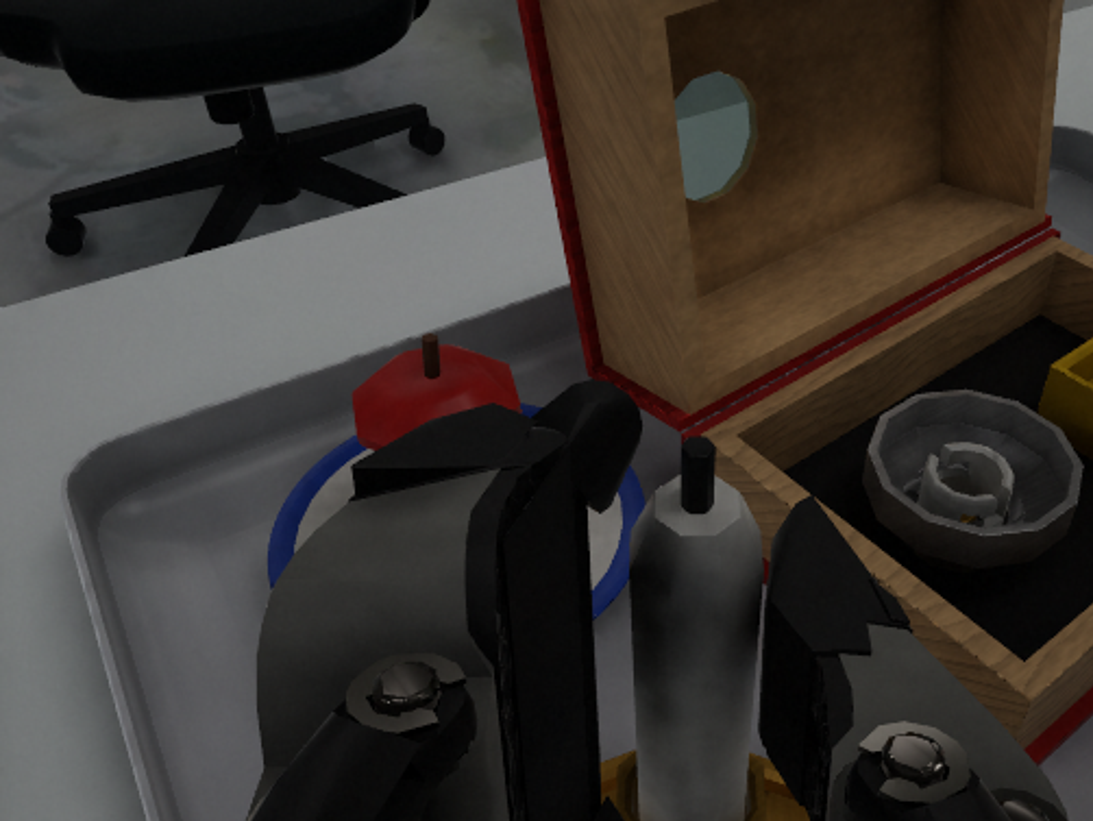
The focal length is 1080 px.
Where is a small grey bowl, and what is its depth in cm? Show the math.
Pixel: (1039, 508)
Edges: (866, 452), (1077, 505)
Apparent size = √((1077 - 866)² + (505 - 452)²) = 218 px
Physical size ≈ 5.4 cm
Depth = focal length × physical size / apparent size = 1080 × 5.4 / 218 = 26.8 cm
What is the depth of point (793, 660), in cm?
11.4
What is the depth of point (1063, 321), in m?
0.367
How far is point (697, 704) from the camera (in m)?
0.138
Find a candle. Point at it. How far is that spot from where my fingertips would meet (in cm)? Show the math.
Where the fingertips would meet: at (696, 556), depth ≈ 14.0 cm
Candle: at (693, 538), depth ≈ 12.1 cm
Ahead = object depth - fingertip depth = 12.1 - 14.0 = -1.9 cm
Right of the fingertips ≈ 0.0 cm
Down from the fingertips ≈ -0.4 cm
Straight-line distance = √(ahead² + right² + down²) = √((-1.9)² + 0.0² + (-0.4)²) = 1.9 cm
